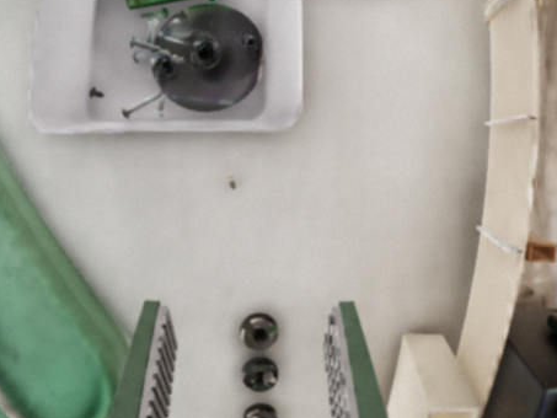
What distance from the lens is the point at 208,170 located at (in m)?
0.183

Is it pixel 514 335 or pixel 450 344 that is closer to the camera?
pixel 514 335

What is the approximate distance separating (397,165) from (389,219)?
27mm

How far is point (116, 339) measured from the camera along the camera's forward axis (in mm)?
178

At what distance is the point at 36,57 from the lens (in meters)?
0.135

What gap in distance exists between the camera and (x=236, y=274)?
0.190m

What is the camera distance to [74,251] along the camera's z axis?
0.183m

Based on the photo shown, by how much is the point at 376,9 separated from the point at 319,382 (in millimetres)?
193

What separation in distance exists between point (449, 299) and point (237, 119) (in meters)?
0.143

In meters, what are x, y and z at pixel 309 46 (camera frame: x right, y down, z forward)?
(0.015, -0.077, 0.180)

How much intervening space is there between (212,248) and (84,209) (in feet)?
0.216

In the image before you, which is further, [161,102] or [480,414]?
[161,102]

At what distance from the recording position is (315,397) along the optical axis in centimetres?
20.1

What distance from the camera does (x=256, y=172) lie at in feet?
0.608

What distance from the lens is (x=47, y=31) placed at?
5.46 inches

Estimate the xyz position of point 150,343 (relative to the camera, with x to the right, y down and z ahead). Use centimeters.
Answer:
(-3.6, 3.8, 10.6)

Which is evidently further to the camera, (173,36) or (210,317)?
(210,317)

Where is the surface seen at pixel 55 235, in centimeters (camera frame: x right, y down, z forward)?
(-11.1, 1.3, 18.1)

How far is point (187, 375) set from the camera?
0.194 m

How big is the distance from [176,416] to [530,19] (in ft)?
0.799

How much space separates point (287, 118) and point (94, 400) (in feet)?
0.495
